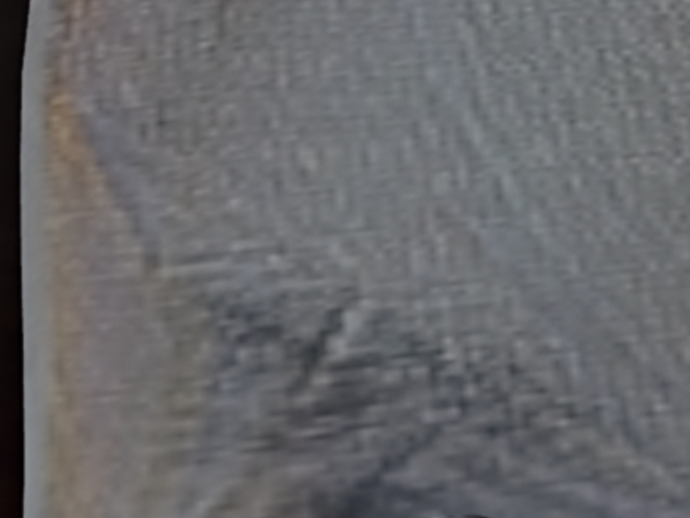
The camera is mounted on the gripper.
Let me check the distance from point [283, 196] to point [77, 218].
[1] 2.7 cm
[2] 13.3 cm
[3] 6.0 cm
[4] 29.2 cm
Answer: [1]
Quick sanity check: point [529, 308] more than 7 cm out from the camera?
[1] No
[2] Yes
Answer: [2]
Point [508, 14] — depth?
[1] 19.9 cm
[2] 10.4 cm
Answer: [1]
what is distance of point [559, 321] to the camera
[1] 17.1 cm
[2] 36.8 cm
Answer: [1]
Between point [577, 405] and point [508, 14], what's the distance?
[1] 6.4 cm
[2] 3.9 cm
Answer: [1]
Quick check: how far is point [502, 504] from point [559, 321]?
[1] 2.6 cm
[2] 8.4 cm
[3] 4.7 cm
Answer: [1]
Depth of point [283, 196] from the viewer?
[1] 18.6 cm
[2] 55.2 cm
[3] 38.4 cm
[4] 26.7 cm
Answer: [1]
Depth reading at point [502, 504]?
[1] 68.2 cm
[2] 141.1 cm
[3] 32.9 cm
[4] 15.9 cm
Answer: [4]
